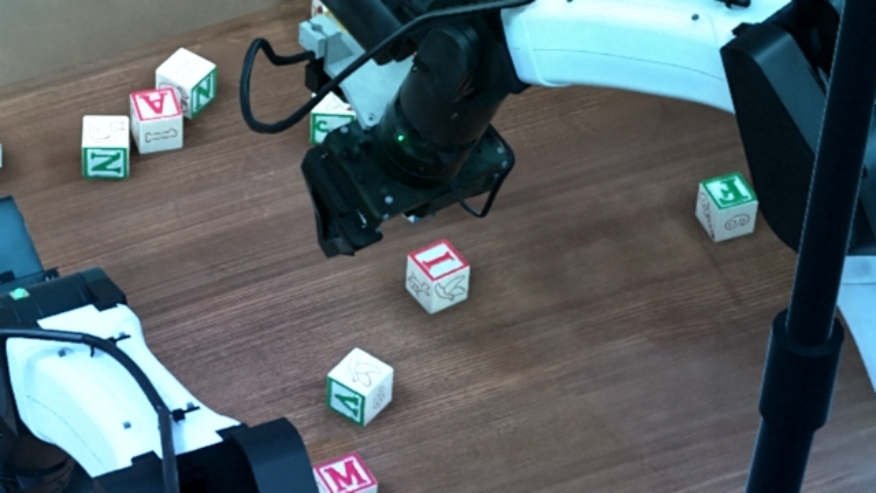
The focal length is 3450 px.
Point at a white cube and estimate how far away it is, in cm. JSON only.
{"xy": [159, 117], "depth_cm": 231.7}
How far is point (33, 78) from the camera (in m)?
2.38
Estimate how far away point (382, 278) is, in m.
2.26
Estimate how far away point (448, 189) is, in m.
2.09
